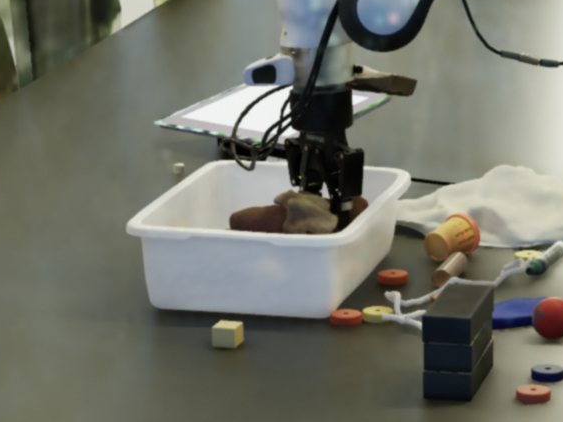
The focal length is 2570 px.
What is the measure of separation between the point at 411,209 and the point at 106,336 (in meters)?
0.585

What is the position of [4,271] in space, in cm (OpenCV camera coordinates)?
(-34.3, 7.5, 318.3)

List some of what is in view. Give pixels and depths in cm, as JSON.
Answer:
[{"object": "dark grey block", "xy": [461, 312], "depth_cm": 263.8}, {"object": "white plastic tub", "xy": [265, 277], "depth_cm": 293.6}]

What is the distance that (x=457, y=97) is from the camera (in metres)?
4.184

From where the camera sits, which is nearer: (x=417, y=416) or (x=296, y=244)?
(x=417, y=416)

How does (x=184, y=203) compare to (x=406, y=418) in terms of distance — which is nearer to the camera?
(x=406, y=418)

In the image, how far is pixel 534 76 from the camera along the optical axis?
14.257ft

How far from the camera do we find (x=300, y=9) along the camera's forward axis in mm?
3001

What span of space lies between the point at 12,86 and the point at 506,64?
86.1 centimetres

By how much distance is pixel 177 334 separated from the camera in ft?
9.521

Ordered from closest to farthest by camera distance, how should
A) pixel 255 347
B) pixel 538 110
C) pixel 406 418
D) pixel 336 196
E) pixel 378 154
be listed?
pixel 406 418, pixel 255 347, pixel 336 196, pixel 378 154, pixel 538 110

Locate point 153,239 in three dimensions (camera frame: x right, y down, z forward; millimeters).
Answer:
(-148, 33, 2961)

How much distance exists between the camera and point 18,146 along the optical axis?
3.887m

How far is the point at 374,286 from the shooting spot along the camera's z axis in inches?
121.29

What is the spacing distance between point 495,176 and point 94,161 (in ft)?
2.349

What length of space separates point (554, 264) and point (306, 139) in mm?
350

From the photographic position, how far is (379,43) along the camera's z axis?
2924 mm

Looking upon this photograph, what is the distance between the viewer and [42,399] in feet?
8.799
